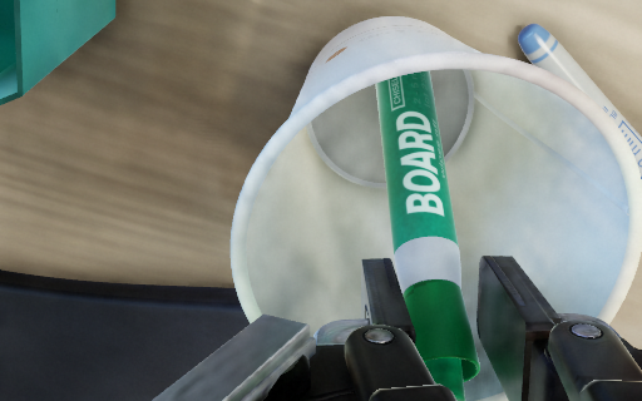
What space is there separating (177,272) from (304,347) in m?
0.171

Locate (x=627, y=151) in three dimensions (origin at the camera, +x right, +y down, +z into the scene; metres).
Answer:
(0.062, -0.010, 0.146)

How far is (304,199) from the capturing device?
22.0 centimetres

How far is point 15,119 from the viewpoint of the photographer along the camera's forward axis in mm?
253

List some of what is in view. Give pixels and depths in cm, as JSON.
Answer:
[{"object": "green cylinder", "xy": [430, 252], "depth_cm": 18.0}]

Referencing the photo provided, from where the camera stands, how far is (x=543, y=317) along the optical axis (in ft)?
0.448

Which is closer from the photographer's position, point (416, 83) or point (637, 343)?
point (416, 83)

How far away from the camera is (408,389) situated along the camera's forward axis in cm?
10.2

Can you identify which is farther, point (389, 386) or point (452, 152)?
point (452, 152)

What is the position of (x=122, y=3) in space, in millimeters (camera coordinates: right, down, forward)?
(-65, -65, 236)

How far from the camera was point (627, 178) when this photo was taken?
14.9cm

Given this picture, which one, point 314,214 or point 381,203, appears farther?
point 381,203

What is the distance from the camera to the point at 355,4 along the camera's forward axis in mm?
238

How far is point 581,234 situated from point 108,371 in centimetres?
18.2

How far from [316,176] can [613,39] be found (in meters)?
0.112

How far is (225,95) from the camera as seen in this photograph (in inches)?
9.86

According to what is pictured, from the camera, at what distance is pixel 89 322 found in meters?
0.269

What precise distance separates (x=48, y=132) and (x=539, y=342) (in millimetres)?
191
